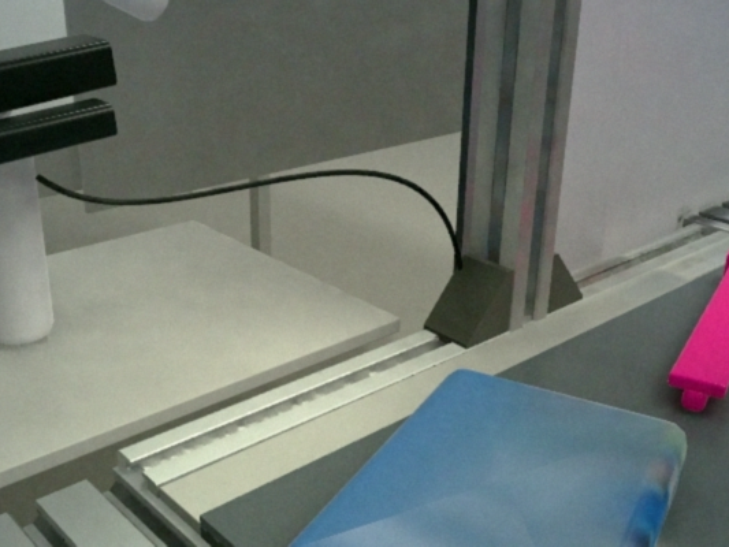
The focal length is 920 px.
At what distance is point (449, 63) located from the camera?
3.426ft

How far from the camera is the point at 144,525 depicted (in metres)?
0.33

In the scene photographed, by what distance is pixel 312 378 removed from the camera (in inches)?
15.64

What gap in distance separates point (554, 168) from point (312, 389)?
0.15 meters

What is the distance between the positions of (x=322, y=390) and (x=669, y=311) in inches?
7.31

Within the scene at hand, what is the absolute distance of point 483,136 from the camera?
426 millimetres

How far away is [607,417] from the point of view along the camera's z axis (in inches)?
12.58

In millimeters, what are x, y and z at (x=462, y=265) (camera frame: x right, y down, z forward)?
(48, -4, 446)

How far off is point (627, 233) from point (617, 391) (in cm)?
20.2

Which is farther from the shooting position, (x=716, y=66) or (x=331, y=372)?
(x=716, y=66)

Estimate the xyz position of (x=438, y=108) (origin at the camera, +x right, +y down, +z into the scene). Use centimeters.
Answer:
(8.5, -19.0, 105.4)

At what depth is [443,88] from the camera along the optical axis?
1050 mm

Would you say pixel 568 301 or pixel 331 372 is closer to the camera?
pixel 331 372

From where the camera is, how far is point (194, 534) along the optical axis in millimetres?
309

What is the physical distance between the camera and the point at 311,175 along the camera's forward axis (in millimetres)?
412

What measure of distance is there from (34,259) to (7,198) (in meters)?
0.03

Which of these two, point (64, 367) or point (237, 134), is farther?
point (237, 134)

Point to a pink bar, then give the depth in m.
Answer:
(716, 331), 0.408 m
